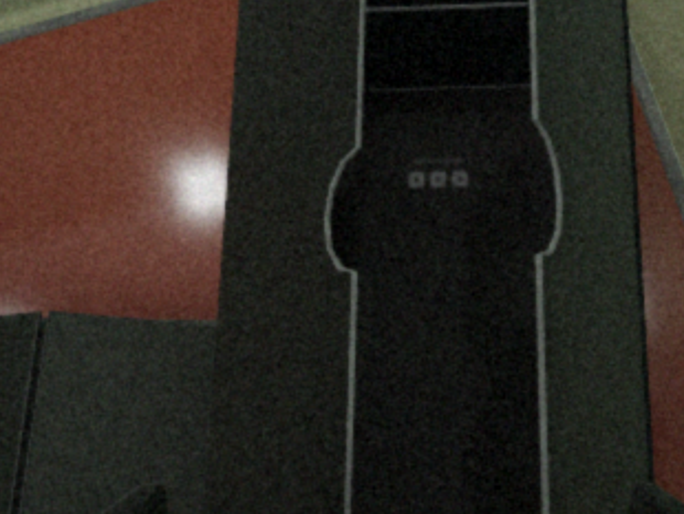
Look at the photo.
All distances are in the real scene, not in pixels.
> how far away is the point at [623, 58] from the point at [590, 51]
The distance is about 0.9 inches.
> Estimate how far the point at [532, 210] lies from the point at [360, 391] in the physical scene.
Approximately 2.8 inches.
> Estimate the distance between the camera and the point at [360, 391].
About 8.8 inches from the camera.
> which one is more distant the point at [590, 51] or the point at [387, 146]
Farther: the point at [387, 146]
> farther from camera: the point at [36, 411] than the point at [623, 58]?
Yes
